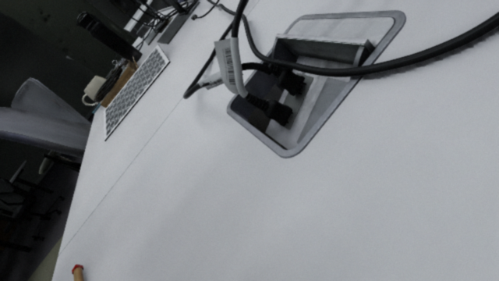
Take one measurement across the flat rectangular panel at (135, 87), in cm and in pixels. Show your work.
True size ~ 30.5 cm
Endpoints: (103, 128), (164, 52)
Size in the image = sqrt((164 - 103)**2 + (128 - 52)**2) = 97 px
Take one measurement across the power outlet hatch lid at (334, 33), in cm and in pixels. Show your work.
True size ~ 4.5 cm
Endpoints: (334, 18), (336, 61)
Size in the image = sqrt((336 - 334)**2 + (61 - 18)**2) = 43 px
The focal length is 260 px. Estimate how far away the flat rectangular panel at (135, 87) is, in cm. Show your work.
Depth = focal length * true size / size in the image = 260 * 30.5 / 97 = 81.8 cm
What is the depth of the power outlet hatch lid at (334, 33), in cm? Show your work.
Depth = focal length * true size / size in the image = 260 * 4.5 / 43 = 27.2 cm
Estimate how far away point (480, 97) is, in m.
0.142
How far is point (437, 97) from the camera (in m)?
0.158
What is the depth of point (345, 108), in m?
0.204
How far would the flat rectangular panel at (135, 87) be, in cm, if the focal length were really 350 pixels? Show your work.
Depth = focal length * true size / size in the image = 350 * 30.5 / 97 = 110.1 cm
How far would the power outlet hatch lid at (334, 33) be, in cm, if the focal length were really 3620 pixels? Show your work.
Depth = focal length * true size / size in the image = 3620 * 4.5 / 43 = 378.8 cm
